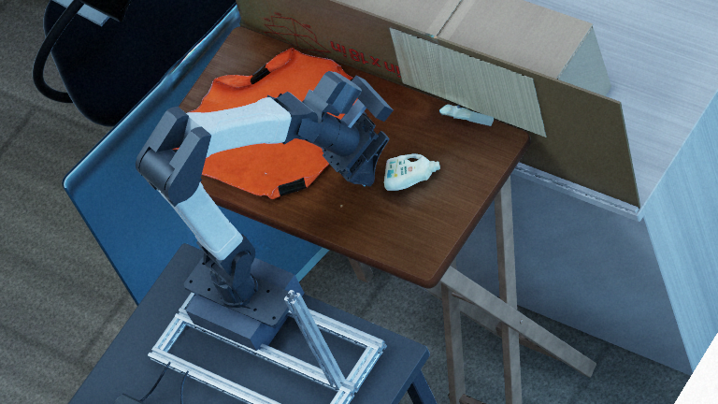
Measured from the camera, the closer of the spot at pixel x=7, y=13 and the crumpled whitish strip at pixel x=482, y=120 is the crumpled whitish strip at pixel x=482, y=120.
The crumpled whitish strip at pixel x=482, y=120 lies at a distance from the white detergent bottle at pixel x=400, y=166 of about 0.6ft.
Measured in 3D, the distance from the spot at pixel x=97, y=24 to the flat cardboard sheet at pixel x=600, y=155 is 4.0ft.
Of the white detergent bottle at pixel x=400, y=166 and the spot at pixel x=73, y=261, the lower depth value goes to the white detergent bottle at pixel x=400, y=166.
